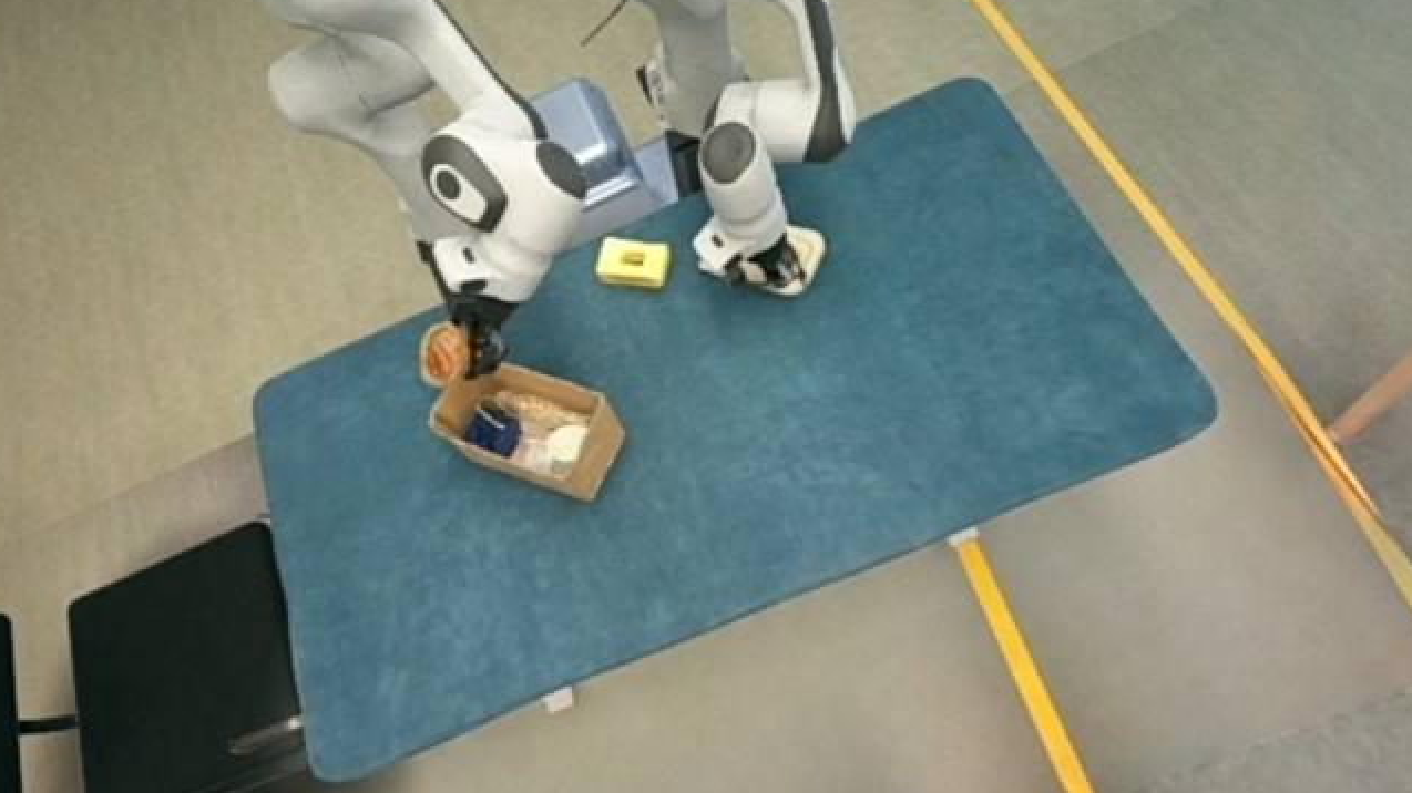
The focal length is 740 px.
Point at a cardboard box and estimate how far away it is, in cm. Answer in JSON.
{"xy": [453, 404], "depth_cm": 112.6}
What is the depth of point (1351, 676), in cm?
154.3
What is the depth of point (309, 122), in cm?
106.6
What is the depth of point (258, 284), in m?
2.418
